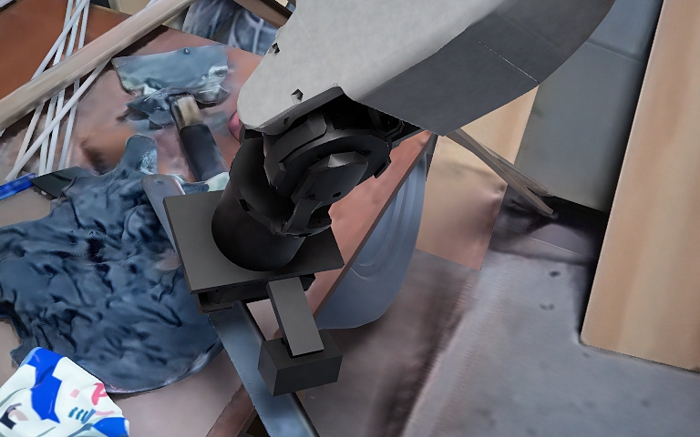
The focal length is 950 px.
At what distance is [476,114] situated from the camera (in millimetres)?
480

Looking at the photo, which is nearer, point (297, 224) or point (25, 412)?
point (297, 224)

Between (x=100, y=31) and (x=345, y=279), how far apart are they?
53.6 cm

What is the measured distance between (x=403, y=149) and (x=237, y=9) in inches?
19.99

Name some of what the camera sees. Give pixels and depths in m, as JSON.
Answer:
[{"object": "long light wooden strip", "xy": [43, 90], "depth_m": 0.971}, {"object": "thin white stick", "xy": [36, 115], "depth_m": 0.970}, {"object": "dark tool handle", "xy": [180, 107], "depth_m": 0.976}, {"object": "crumpled blue-grey sheet", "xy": [211, 66], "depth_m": 1.067}]

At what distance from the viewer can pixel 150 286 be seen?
768 millimetres

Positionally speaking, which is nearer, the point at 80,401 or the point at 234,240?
the point at 234,240

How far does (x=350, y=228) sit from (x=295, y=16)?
17.85 inches

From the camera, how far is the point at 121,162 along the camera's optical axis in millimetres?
829

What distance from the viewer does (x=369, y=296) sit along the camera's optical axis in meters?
1.542

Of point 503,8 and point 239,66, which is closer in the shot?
point 503,8

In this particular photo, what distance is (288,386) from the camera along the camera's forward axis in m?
0.550

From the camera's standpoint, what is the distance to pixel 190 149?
926 millimetres

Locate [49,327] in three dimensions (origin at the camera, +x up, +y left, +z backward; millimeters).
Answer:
(-84, 232, -730)

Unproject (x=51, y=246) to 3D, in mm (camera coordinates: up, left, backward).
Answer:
(-22, 240, -761)

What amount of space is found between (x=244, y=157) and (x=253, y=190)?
2.2 cm

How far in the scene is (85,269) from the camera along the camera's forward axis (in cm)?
74.7

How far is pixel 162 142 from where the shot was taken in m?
0.973
